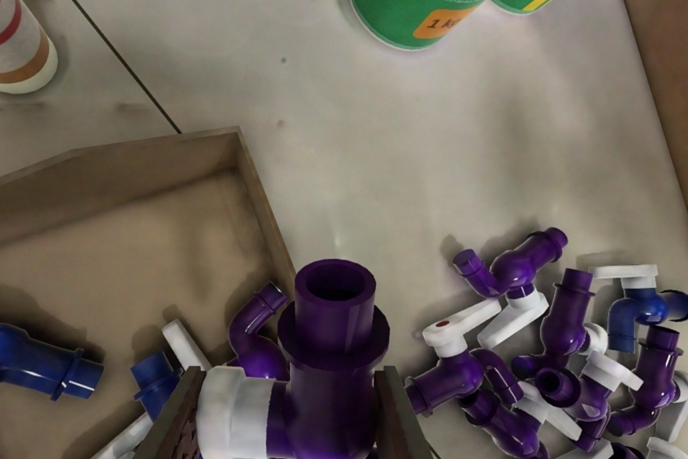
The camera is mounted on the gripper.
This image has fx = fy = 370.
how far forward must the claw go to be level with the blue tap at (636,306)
about 17.3 centimetres
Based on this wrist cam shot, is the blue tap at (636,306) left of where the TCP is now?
no
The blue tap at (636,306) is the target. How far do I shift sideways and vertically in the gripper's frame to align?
26.4 centimetres right and 5.6 centimetres down
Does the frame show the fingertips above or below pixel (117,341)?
below
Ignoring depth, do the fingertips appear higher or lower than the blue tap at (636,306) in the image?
lower
